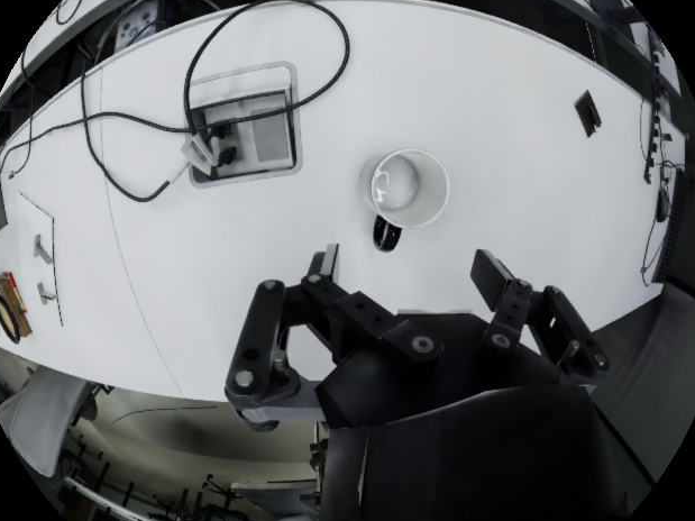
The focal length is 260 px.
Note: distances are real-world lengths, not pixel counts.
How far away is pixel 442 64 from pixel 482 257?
309 mm

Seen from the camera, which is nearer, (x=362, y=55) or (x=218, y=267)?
(x=362, y=55)

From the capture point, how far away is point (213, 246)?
1.139ft

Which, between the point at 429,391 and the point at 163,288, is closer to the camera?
the point at 429,391

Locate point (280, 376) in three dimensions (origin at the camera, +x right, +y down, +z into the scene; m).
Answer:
(-0.021, 0.036, 0.075)

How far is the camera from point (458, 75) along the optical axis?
28.7 cm

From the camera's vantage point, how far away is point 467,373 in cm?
6.9

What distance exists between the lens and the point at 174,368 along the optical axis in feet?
1.397

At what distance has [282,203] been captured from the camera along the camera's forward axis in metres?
0.336

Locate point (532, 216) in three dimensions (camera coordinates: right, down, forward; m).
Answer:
(0.318, -0.075, 0.373)

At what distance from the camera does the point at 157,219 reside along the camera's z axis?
323 millimetres

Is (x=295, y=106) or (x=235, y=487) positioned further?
(x=235, y=487)

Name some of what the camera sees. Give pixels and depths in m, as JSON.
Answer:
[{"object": "mug", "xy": [415, 186], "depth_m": 0.333}, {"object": "white rectangular board", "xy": [51, 286], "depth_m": 0.328}, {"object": "desk outlet box", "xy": [197, 118], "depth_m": 0.289}, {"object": "small black plate", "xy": [588, 113], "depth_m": 0.295}]

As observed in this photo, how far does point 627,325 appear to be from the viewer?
87.2cm

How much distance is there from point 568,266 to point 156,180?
76.4cm

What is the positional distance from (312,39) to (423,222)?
277mm

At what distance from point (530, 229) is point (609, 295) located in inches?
18.00

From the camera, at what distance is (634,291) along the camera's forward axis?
1.647 ft
